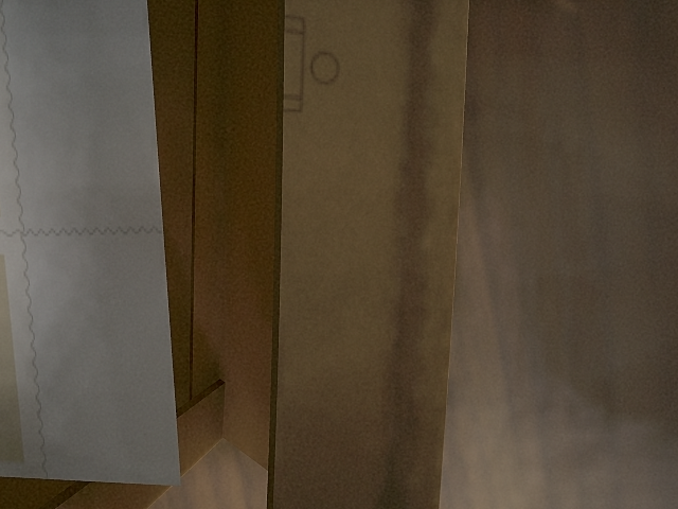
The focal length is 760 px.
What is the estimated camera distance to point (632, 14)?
0.130m

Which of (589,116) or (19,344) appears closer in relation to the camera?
(19,344)

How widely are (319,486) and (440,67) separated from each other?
4.8 cm

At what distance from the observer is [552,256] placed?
137 millimetres

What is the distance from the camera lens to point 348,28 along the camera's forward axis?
77 millimetres

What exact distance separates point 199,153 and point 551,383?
0.254 ft

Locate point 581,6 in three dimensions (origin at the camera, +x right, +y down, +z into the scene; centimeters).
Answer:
(4.2, -4.2, 13.1)

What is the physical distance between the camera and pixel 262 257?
0.130 meters

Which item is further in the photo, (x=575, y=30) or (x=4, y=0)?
(x=575, y=30)

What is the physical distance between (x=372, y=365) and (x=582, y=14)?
8.0cm

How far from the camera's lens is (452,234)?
0.279 ft

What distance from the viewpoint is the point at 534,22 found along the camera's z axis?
0.133 metres

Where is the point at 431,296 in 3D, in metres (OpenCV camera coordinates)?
(0.010, 0.005, 0.085)

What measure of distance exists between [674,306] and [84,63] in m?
0.108

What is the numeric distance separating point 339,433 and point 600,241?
0.072 metres

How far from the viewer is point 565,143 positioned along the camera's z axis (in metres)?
0.134

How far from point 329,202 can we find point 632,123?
76mm

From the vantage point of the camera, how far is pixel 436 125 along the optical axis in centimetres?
8.2

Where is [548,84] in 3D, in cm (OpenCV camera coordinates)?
(3.7, -3.0, 13.4)

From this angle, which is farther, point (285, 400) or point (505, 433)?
point (505, 433)

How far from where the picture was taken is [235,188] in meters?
0.139
